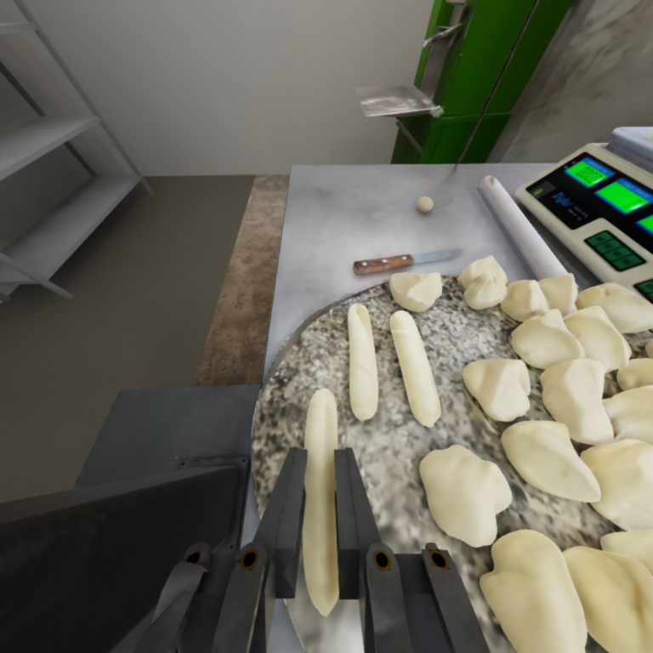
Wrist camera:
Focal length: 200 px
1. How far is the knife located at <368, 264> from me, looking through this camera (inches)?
Seen from the camera, the knife located at <368, 264> lies at a depth of 11.5 in.
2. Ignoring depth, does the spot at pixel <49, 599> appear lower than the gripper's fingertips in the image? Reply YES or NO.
YES.
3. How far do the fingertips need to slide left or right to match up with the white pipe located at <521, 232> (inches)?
Lining my fingers up with the white pipe located at <521, 232> takes a sideways move of 12.6 in to the right.
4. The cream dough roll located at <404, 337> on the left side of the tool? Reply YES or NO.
NO
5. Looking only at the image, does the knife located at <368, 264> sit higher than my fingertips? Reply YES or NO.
YES.
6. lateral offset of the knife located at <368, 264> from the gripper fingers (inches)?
Laterally, the knife located at <368, 264> lies away from the gripper tips by 2.6 in to the right.
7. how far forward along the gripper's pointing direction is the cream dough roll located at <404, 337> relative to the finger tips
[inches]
In the gripper's forward direction, the gap from the tips to the cream dough roll located at <404, 337> measures 2.9 in.
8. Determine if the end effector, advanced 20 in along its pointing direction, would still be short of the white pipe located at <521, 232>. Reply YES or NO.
NO
